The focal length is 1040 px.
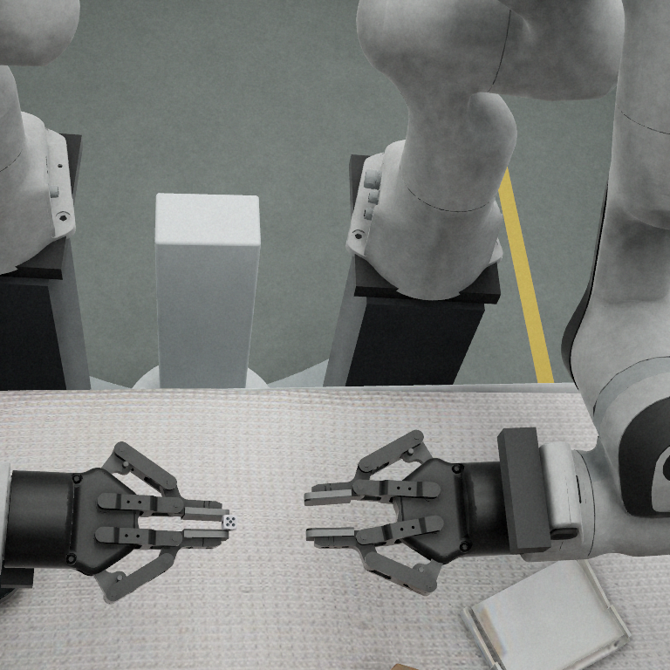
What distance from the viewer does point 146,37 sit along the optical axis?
2370mm

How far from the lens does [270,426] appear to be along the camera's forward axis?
1.098 metres

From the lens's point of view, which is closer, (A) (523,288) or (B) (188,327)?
(B) (188,327)

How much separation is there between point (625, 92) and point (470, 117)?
38.4cm

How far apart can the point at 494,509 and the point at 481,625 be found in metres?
0.249

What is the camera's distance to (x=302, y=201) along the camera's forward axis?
2.161m

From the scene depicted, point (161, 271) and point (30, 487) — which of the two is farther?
point (161, 271)

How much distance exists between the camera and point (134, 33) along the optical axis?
7.781 feet

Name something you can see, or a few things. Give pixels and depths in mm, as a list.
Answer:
- white plastic tray (541, 631): 1007 mm

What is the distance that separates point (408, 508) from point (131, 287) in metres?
1.270

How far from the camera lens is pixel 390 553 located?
1.037m

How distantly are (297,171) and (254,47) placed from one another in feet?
1.257

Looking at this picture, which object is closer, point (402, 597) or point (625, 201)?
point (625, 201)

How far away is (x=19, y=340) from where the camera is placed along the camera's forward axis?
1.253m

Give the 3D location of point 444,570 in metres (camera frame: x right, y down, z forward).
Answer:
(0.109, 0.234, 1.034)

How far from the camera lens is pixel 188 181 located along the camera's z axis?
7.065 feet

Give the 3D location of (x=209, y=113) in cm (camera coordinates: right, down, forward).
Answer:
(-27.2, -48.1, 226.4)

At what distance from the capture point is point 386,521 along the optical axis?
1.055 metres
